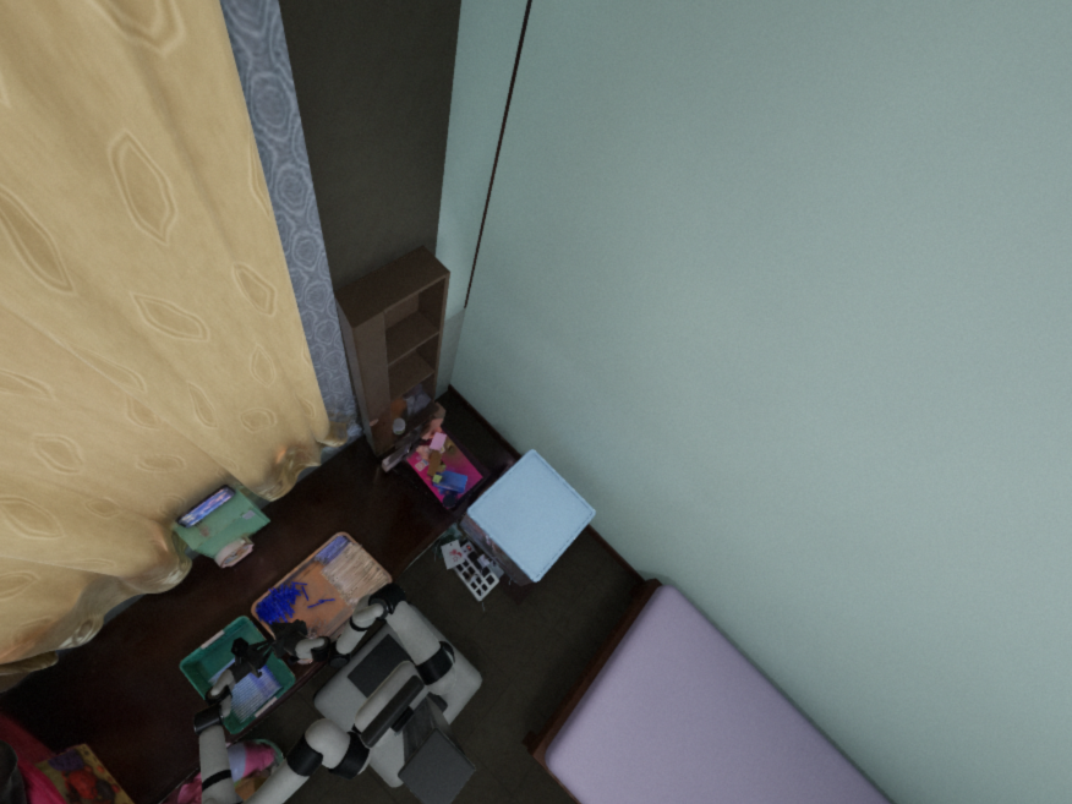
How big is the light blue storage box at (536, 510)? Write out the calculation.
Actual span ~ 49.0 cm
Endpoints: (490, 557), (566, 481)
Apparent span = sqrt((566 - 490)**2 + (557 - 481)**2) = 107 px
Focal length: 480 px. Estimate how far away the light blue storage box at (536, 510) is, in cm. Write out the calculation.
Depth = focal length * actual span / apparent span = 480 * 49.0 / 107 = 219.8 cm
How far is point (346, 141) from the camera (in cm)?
94.4
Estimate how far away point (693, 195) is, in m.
1.079
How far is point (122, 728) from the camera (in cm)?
149.2
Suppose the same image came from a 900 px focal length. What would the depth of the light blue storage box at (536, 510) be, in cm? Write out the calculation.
Depth = focal length * actual span / apparent span = 900 * 49.0 / 107 = 412.1 cm
